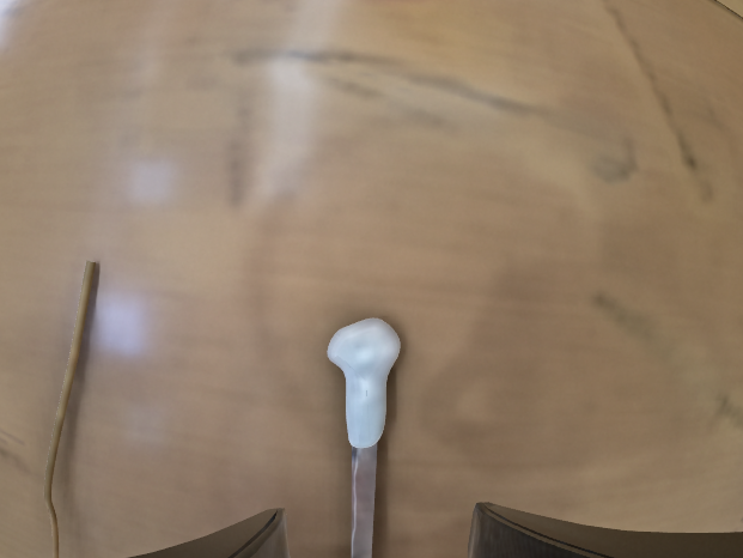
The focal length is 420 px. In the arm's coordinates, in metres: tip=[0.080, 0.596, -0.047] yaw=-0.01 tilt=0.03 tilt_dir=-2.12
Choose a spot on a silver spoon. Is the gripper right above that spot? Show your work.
Silver spoon: at (370, 337)
Going straight down, the gripper lands at: (367, 434)
Offset right in the image ≈ 0.001 m
Offset up in the image ≈ 0.028 m
Image right, in the arm's axes = (cos(yaw), sin(yaw)) = (cos(-0.01), sin(-0.01)) = (1.000, -0.010)
Image up, in the arm's axes = (-sin(yaw), cos(yaw)) = (0.010, 1.000)
Move = offset right × image right + offset up × image up = 0.001 × (1.000, -0.010) + 0.028 × (0.010, 1.000) = (0.001, 0.028) m
New position = tip + move = (0.080, 0.596) + (0.001, 0.028) = (0.081, 0.624) m
Distance to move = √(0.001² + 0.028²) = 0.028 m
Lined up (within 0.02 m)? 0.028 ≥ 0.02, so no
